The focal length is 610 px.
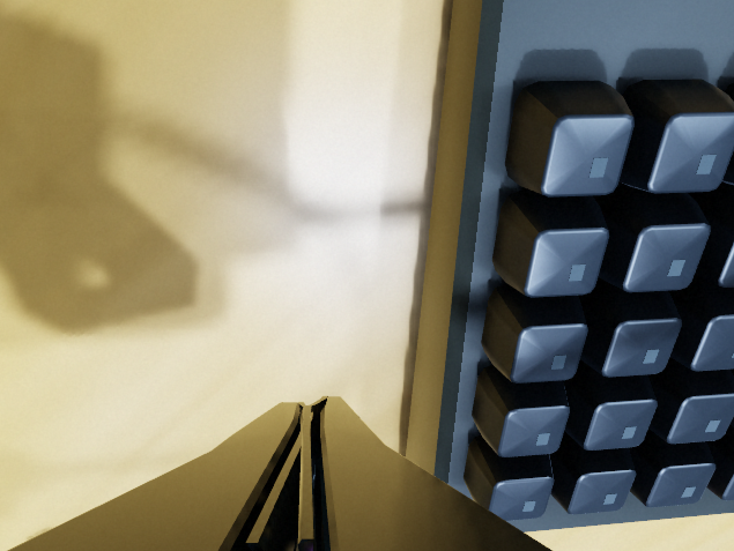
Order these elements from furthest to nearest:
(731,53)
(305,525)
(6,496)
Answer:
(6,496)
(731,53)
(305,525)

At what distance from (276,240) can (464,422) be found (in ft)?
0.198

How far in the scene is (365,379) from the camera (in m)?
0.168

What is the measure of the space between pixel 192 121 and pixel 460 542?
0.101 meters

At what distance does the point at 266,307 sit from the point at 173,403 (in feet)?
0.131

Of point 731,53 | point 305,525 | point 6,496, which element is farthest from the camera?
point 6,496

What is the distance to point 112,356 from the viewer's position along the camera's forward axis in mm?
151

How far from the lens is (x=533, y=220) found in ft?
0.357

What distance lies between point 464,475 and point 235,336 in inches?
2.59

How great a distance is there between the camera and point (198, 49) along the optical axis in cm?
11.5

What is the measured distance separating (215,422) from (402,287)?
0.065 m

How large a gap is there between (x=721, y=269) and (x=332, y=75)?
3.29 inches

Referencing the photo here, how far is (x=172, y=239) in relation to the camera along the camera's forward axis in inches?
5.36

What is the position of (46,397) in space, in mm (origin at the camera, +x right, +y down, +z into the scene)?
(-83, 32, 156)

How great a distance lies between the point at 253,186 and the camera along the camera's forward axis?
13.2 centimetres

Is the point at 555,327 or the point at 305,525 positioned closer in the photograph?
the point at 305,525

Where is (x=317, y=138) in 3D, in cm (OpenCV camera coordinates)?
(-1.1, -2.9, 12.8)

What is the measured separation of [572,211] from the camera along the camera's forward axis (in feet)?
0.363

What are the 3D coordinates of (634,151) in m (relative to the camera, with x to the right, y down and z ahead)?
(0.046, -0.022, 0.108)

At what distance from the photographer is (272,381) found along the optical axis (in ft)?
0.537

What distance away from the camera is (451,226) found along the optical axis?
12.5cm

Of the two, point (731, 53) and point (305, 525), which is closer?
point (305, 525)
